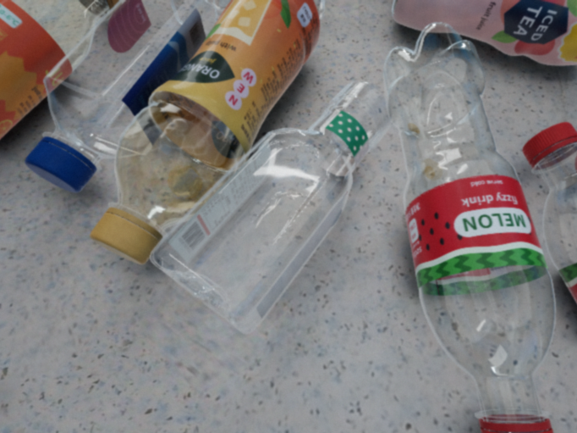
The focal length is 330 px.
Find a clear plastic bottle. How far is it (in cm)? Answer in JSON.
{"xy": [295, 172], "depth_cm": 16.8}
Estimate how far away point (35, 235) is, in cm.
20.5
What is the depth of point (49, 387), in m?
0.176
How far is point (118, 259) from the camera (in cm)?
20.3
